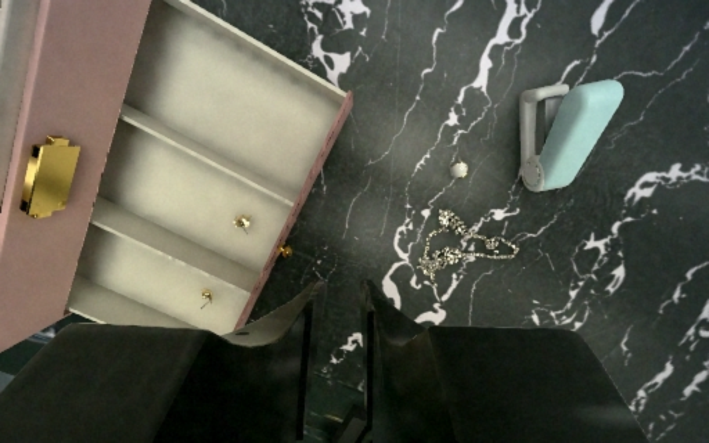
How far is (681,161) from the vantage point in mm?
184

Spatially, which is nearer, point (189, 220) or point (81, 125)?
point (81, 125)

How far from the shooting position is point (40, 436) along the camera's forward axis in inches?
0.99

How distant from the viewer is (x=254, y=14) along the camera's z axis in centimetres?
16.3

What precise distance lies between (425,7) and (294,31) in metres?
0.087

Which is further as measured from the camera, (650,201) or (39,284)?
(650,201)

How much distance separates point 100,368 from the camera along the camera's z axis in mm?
29

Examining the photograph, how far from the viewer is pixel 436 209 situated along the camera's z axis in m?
0.194

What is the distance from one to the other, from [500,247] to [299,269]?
0.539ft

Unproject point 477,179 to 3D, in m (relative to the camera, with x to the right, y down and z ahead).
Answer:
(0.092, -0.032, 0.188)

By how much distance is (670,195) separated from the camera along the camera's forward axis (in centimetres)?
19.1

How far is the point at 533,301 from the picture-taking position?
0.213 metres

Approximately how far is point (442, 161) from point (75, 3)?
20.3 centimetres

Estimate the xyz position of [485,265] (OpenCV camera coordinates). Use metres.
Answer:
(0.107, 0.036, 0.205)

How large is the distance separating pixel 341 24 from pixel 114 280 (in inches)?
10.24

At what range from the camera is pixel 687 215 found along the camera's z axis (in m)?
0.194

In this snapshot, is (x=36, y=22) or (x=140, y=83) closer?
(x=36, y=22)
